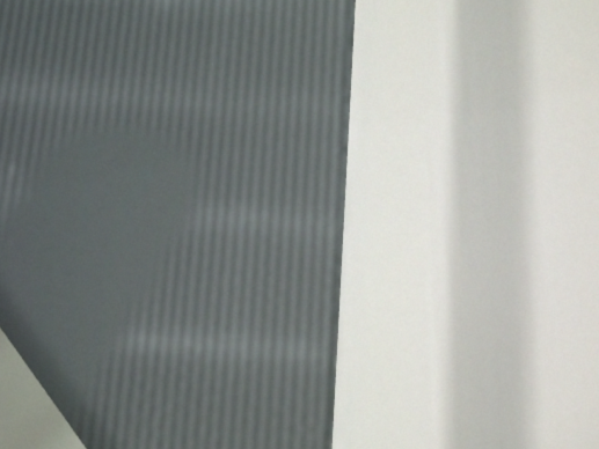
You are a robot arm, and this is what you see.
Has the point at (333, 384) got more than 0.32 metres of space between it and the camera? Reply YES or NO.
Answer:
NO
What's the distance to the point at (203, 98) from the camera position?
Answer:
0.154 metres
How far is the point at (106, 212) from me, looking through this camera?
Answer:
0.149 metres
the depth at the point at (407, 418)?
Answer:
0.133 metres
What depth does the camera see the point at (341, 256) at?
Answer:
0.143 metres
